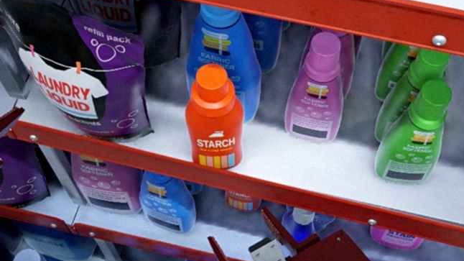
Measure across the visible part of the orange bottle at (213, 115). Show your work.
Actual size ≈ 5.8 cm
Edges: (184, 115), (243, 117)
Size in pixels = √((243 − 184)² + (117 − 115)²) = 59 px
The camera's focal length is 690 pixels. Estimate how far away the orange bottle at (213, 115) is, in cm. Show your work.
Depth = focal length × actual size / size in pixels = 690 × 5.8 / 59 = 67.8 cm
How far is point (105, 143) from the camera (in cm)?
76.1
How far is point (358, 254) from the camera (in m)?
0.646
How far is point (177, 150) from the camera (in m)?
0.780
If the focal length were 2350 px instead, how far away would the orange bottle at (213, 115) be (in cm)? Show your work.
Depth = focal length × actual size / size in pixels = 2350 × 5.8 / 59 = 231.0 cm
